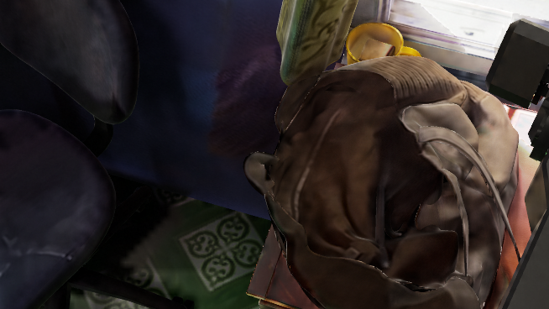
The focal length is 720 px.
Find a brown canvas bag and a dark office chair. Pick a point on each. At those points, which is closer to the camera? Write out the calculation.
Brown canvas bag: pixel (431, 223), depth ≈ 76.5 cm
Dark office chair: pixel (44, 185), depth ≈ 120.6 cm
Comparison: 76.5 < 120.6
Answer: brown canvas bag
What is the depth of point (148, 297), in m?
1.437
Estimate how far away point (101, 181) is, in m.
1.212
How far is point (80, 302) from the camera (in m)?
1.522
